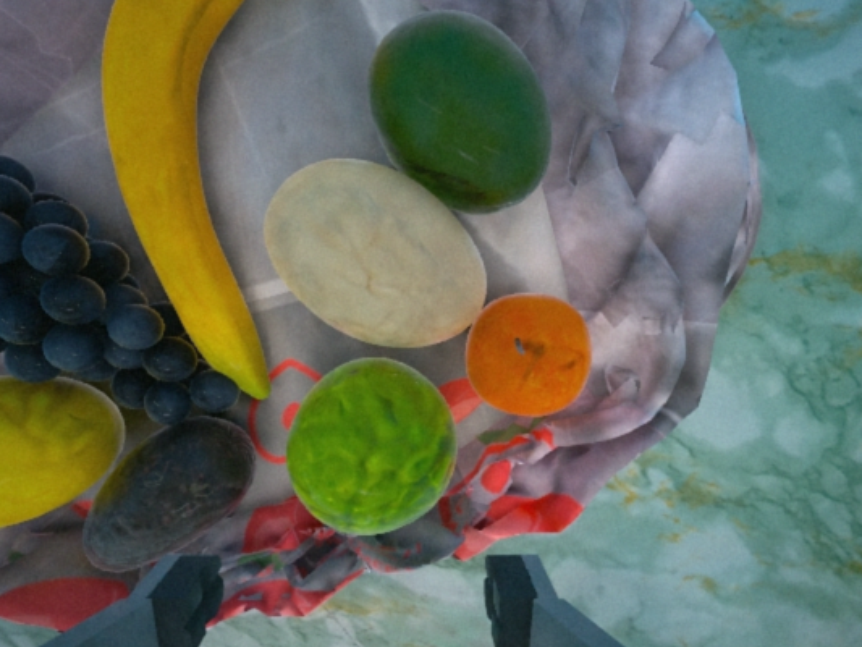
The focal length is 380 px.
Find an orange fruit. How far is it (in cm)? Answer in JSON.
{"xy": [526, 363], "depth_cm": 14.1}
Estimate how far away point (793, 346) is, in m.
0.191
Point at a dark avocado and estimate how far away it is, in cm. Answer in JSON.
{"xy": [172, 468], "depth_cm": 15.2}
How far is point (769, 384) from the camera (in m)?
0.195
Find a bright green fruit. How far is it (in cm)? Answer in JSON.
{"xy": [390, 421], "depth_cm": 13.3}
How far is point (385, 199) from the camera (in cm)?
11.9
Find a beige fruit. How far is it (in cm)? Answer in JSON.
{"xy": [395, 241], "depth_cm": 11.9}
